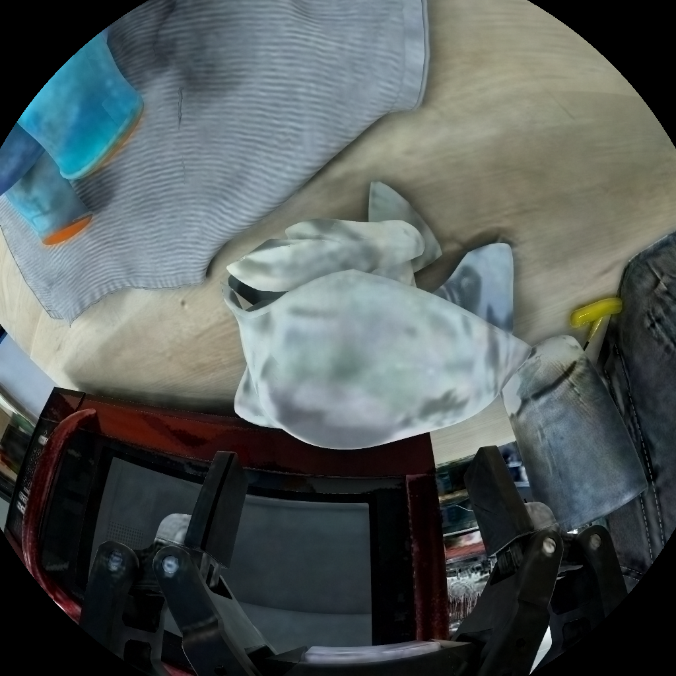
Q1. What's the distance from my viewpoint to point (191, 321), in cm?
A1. around 17.5cm

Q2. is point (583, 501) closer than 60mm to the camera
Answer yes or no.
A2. no

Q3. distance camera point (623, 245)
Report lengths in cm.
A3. around 11.3cm

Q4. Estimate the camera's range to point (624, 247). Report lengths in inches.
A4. around 4.5in

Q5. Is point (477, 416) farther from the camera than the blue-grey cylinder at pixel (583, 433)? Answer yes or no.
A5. yes

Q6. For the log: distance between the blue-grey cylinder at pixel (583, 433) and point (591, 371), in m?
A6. around 0.060m

